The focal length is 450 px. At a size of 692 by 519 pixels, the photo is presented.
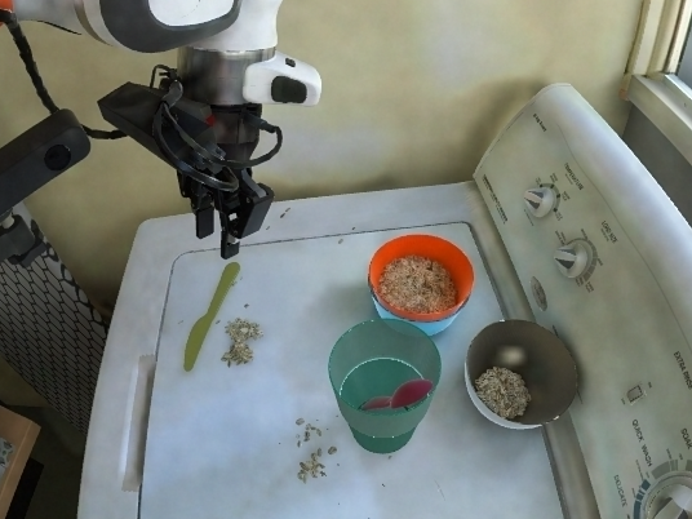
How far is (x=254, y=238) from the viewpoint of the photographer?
649 millimetres

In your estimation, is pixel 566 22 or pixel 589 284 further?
pixel 566 22

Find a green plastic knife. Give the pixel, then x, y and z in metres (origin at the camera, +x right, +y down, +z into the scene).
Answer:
[194,338], at (-0.186, 0.099, 0.527)

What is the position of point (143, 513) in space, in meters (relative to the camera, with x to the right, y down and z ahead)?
(-0.212, 0.271, 0.392)

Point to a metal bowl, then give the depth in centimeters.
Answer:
[523, 346], 47.1 centimeters

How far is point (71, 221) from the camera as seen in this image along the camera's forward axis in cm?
74.9

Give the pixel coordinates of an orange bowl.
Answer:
(422, 248)

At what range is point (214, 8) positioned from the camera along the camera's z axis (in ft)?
0.861

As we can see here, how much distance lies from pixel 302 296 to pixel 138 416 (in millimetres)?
256

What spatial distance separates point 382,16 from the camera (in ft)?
1.772

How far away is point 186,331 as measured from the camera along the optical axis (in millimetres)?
542

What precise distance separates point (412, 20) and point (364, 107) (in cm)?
15.4

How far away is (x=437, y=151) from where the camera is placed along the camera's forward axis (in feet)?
2.367

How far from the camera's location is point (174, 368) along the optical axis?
507 mm

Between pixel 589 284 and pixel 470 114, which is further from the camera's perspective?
pixel 470 114

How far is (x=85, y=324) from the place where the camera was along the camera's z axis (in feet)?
2.726

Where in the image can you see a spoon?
[413,394]

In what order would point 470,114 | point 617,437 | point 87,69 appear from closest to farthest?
point 617,437 → point 87,69 → point 470,114

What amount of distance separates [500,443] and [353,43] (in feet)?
1.741

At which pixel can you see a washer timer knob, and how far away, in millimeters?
(669, 501), 261 millimeters

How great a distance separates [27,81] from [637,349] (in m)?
0.858

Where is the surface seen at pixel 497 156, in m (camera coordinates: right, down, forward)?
(0.221, -0.148, 0.618)
